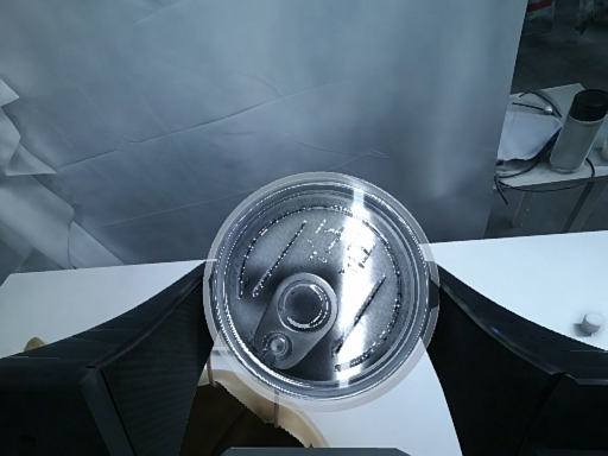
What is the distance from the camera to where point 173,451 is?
8.7cm

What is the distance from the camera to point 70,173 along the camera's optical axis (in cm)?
102.7

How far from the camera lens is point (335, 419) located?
1.590 feet

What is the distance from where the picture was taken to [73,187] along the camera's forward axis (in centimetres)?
106.4

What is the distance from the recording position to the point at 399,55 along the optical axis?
0.670m

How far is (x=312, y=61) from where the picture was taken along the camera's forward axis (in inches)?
29.14

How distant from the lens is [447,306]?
96 mm

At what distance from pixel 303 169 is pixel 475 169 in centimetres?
44.1

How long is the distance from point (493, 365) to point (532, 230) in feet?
5.362

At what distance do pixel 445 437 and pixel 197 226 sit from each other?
0.984m

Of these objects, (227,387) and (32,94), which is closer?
(227,387)

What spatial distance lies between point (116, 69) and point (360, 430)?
0.901 m

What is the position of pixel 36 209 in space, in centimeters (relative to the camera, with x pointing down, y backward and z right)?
(-5.7, -103.2, -82.6)

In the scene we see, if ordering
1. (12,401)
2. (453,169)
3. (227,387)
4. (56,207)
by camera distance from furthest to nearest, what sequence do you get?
1. (56,207)
2. (453,169)
3. (227,387)
4. (12,401)

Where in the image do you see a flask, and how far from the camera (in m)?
[572, 147], 0.780 m

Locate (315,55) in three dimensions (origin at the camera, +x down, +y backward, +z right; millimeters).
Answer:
(-377, -729, 25)

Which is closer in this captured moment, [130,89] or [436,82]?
[436,82]

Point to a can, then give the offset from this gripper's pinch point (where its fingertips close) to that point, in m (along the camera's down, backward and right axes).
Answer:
(331, 248), offset (-0.014, 0.023, 0.003)

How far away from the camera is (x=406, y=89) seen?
71.2 cm
